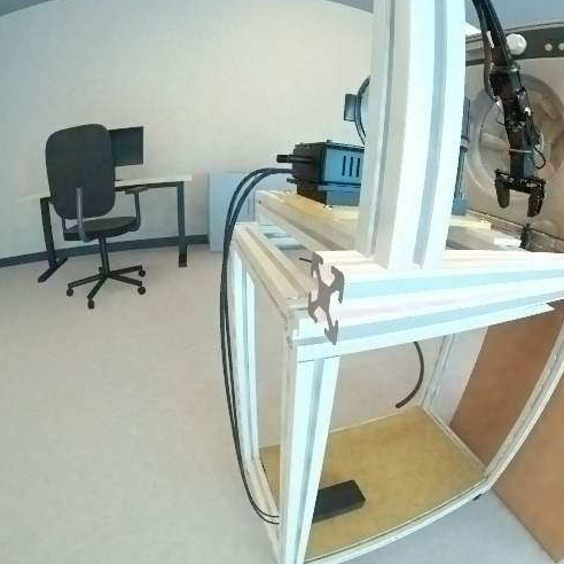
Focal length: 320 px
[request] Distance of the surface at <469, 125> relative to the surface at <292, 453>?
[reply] Approximately 0.734m
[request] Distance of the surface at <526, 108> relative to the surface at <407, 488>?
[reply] Approximately 0.841m
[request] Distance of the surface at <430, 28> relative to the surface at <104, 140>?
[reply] Approximately 1.831m
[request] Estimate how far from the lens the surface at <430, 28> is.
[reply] Approximately 0.106m
